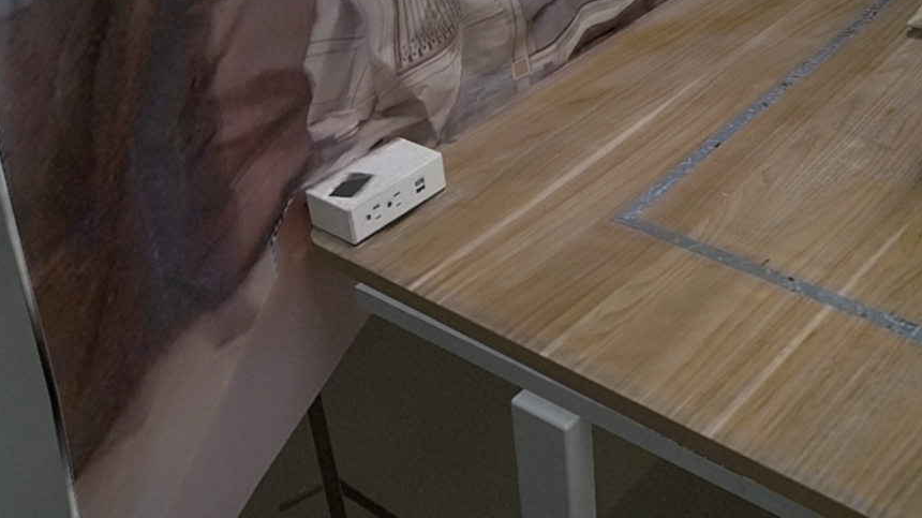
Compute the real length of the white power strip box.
Approximately 0.16 metres.
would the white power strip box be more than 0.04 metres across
Yes.
